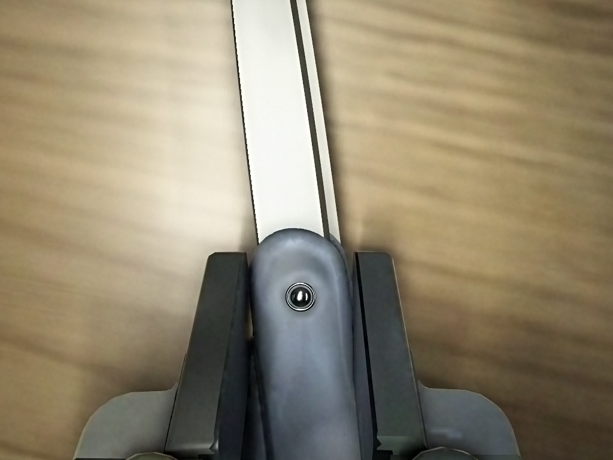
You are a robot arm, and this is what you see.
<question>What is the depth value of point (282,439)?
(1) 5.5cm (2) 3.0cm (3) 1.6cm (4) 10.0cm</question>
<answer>4</answer>
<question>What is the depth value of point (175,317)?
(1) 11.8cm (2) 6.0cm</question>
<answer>1</answer>
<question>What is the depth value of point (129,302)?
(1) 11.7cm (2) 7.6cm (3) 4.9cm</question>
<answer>1</answer>
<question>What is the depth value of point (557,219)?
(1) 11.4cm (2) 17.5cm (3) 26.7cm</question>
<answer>1</answer>
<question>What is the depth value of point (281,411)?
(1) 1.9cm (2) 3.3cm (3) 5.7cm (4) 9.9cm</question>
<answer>4</answer>
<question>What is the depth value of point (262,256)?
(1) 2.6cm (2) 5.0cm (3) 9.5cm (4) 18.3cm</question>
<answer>3</answer>
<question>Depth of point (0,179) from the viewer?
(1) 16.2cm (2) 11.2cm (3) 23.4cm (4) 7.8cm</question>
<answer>2</answer>
